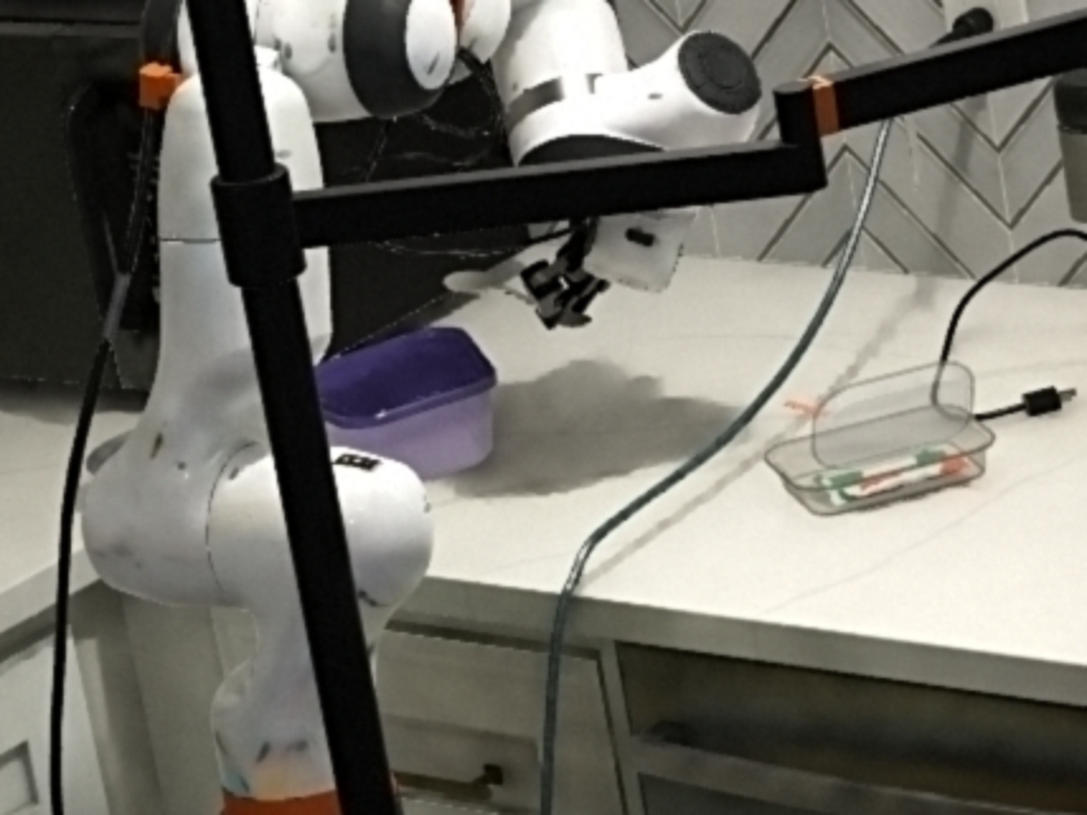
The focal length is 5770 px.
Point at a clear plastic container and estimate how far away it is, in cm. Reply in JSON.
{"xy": [900, 435], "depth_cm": 410.8}
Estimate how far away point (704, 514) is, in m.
4.188
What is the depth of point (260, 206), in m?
3.365
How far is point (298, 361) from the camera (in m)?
3.402
